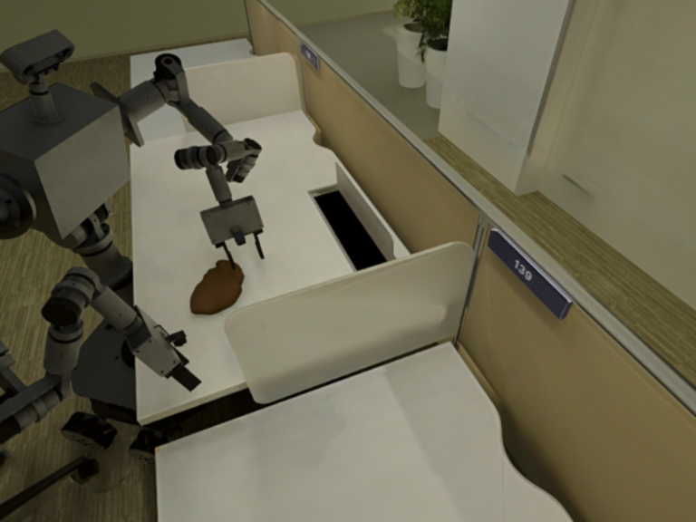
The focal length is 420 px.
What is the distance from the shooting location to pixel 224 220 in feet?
3.53

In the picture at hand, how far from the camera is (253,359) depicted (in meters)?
0.91

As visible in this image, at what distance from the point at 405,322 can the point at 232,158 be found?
64.2 centimetres

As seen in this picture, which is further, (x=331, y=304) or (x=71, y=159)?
(x=71, y=159)

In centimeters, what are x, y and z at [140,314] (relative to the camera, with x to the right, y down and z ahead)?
(-40.9, 10.6, 82.2)

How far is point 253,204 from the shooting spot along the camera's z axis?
1088mm

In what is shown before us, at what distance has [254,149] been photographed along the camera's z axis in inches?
49.38

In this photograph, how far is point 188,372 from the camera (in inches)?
33.41

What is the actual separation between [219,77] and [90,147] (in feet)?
3.15

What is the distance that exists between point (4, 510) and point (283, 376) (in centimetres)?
120.5

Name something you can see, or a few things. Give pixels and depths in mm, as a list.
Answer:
- grey cable hatch (343, 183): 1467 mm
- blue number plate (495, 245): 871 mm

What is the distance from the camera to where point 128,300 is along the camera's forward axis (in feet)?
4.59

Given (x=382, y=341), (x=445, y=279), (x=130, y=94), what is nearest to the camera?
(x=445, y=279)

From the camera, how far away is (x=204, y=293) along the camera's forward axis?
113.3 centimetres

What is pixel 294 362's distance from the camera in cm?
97.7

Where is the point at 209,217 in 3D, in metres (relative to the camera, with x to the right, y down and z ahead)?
(-0.351, -0.109, 1.060)

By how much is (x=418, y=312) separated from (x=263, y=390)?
41.9 centimetres
